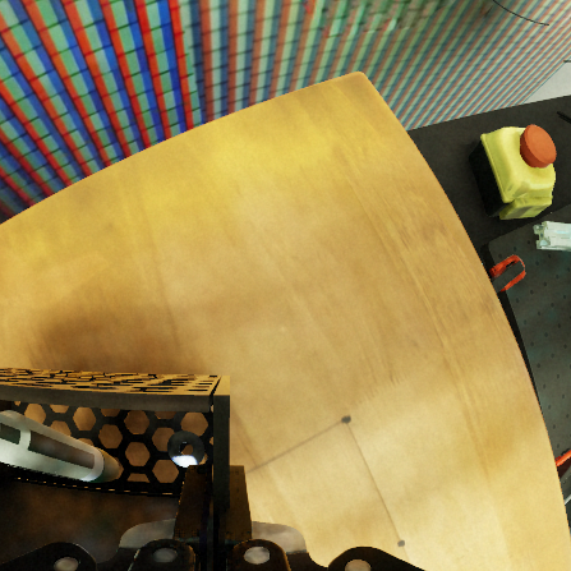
Please report the distance between the lens and the marker @ (50,446). Answer in centimeters. A rough figure will do.
The marker @ (50,446) sits about 11 cm away.
What is the distance between the camera and the emergency stop button @ (509,171)? Answer in centimeters. A rough figure will do.
It's roughly 37 cm from the lens.
So how far is the marker @ (50,446) from the emergency stop button @ (509,171)? Answer in centimeters. A rough figure will do.
43 cm or so.
Where along the depth axis is the spot at (397,409), counting from the camera? Answer in centimeters. A rough figure will do.
I'd say 25 cm.
